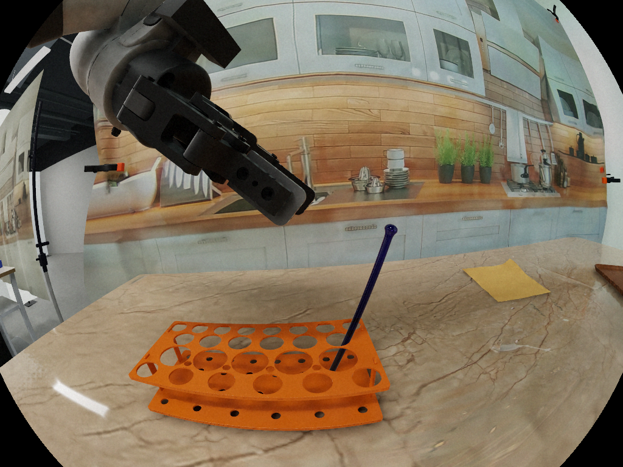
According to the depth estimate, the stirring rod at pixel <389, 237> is 165 millimeters from the camera.
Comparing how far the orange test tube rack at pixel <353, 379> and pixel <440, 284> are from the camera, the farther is pixel <440, 284>.
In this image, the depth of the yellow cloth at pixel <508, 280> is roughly 354 millimeters.
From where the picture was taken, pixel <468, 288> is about 358 millimeters away.
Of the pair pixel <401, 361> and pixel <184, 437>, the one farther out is pixel <401, 361>.
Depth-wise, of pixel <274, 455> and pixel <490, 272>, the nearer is pixel <274, 455>.
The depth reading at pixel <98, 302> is 338 millimeters.
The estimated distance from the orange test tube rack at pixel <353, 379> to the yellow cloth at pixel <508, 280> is 400 millimeters.
